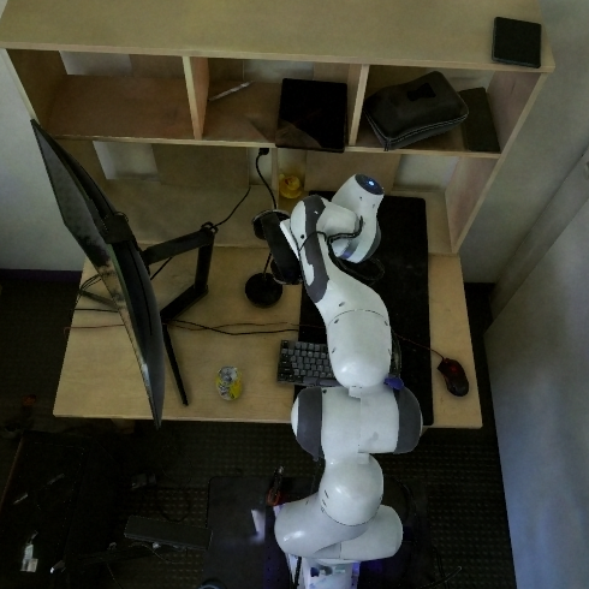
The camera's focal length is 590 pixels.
the flat black box at pixel column 524, row 35 camera depth (cm): 133
depth at the black gooseneck stand at pixel column 260, row 285 (cm): 186
camera range to the black monitor at pixel column 118, row 274 (cm): 126
further back: the point at column 466, row 503 or the point at column 450, row 370: point at column 466, row 503
dist the flat black box at pixel column 524, row 35 to the black gooseneck stand at pixel column 260, row 285 (cm): 99
Euclidean the point at column 237, row 93–the black monitor at pixel column 118, row 274 (cm): 65
the point at column 479, row 500 z-depth (cm): 233
range to the point at column 204, row 456 (cm): 237
